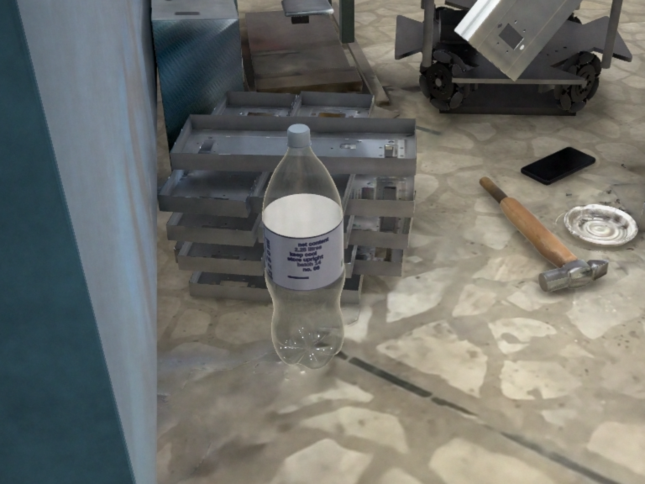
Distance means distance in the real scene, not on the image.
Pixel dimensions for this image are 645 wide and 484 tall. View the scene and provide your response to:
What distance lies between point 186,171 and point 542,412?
2.153ft

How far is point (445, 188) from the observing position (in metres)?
1.547

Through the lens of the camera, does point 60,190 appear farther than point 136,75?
No

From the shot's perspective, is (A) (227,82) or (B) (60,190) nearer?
(B) (60,190)

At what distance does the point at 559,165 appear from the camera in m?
1.587

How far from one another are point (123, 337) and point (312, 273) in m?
0.344

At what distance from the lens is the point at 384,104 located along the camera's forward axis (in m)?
1.860

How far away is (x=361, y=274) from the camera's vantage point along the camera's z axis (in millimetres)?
1274

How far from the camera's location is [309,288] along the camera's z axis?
103.1cm

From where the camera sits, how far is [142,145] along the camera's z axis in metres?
1.167

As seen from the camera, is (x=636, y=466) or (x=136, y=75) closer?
(x=636, y=466)

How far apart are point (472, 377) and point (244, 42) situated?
141.6 centimetres

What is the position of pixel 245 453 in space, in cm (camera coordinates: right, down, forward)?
(-9.9, 27.3, 101.7)

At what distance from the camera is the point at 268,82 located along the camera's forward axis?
192.9 centimetres

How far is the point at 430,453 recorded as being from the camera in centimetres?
100.9

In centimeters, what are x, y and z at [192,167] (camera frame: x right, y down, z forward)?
(-20.0, -11.5, 121.3)

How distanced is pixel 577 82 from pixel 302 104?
59.9 centimetres
